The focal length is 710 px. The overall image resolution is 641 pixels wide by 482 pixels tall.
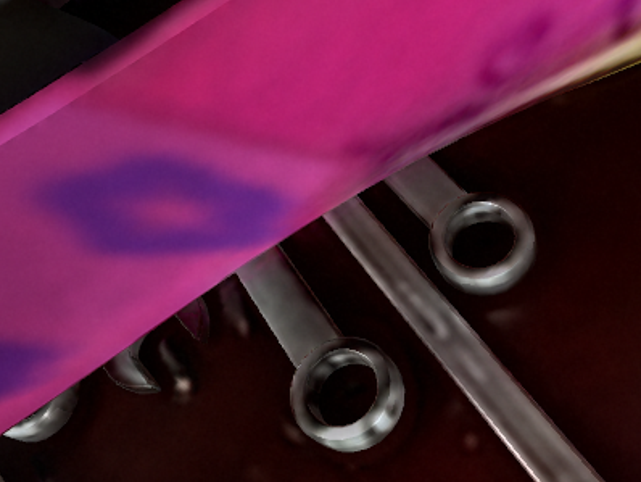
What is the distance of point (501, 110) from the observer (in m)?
0.08

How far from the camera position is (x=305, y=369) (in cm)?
12.4

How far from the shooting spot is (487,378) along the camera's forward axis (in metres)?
0.11

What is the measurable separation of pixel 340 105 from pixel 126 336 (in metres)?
0.03

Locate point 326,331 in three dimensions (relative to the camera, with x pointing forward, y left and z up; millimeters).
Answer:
(129, -1, -17)

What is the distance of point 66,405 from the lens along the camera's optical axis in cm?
14.5

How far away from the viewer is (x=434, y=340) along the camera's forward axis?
121 millimetres

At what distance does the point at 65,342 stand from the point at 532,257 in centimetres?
8.4

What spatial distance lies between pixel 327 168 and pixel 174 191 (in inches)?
0.67

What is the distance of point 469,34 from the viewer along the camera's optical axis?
63 millimetres

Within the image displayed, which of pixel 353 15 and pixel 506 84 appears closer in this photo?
pixel 353 15

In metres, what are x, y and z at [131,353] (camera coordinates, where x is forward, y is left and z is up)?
(0.144, 0.039, -0.023)

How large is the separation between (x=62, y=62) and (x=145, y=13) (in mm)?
62

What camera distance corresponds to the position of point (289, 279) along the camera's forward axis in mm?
137

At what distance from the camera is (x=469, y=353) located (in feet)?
0.39

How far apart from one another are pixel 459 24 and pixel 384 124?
0.01m

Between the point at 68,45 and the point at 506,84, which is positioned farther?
the point at 506,84

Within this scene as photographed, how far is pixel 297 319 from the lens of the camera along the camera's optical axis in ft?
0.43

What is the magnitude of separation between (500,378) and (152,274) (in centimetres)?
7.0

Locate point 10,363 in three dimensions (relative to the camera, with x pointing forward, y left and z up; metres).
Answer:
(0.058, 0.026, -0.010)
